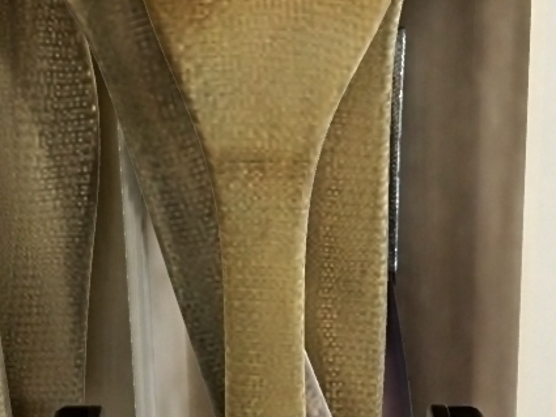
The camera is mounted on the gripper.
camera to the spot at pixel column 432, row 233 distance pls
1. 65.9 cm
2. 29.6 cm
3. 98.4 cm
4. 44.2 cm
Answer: 2. 29.6 cm
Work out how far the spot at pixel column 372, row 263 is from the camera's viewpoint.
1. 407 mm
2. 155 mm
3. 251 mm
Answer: 3. 251 mm
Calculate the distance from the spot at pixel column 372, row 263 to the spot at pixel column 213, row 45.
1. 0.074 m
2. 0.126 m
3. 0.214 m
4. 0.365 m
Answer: 1. 0.074 m
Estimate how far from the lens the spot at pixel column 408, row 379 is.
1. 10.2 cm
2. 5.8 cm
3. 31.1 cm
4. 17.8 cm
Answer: 3. 31.1 cm
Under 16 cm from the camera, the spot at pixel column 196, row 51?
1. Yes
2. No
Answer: 2. No
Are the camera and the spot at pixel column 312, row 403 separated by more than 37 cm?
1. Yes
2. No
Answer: 2. No
